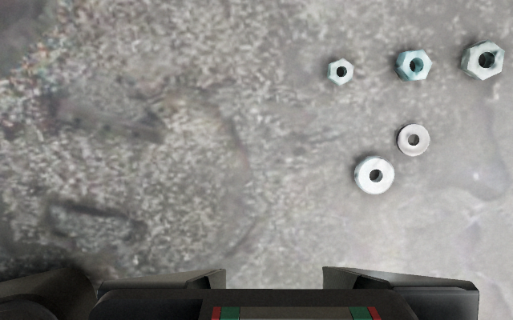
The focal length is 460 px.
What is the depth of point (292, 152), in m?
0.262
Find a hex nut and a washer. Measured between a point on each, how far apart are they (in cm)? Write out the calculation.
Hex nut: pixel (471, 61), depth ≈ 24.8 cm
Washer: pixel (375, 184), depth ≈ 25.9 cm
Difference in the image plane ≈ 8.4 cm
Depth difference = 25.9 - 24.8 = 1.1 cm
Total distance = √(difference in the image plane² + depth difference²) = √(8.4² + 1.1²) = 8.5 cm
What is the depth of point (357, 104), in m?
0.260
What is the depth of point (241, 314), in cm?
9.0
